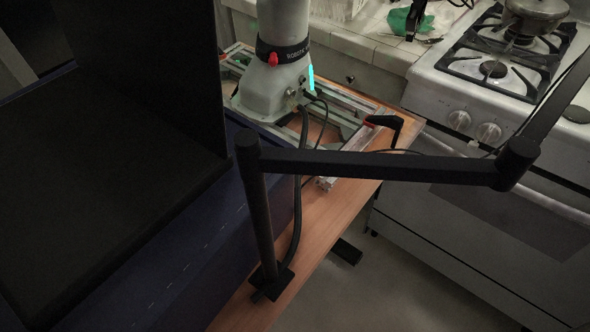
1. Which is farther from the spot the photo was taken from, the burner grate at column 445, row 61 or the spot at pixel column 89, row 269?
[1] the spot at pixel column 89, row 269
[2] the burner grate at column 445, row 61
2
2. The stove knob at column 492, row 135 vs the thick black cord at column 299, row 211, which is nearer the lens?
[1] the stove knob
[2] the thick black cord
2
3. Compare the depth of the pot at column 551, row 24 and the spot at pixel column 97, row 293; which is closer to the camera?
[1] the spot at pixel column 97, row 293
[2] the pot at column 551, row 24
1
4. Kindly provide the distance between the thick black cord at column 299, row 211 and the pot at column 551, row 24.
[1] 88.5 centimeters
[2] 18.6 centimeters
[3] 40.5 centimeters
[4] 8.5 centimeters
1
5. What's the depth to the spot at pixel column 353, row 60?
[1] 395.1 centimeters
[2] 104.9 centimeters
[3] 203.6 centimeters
2
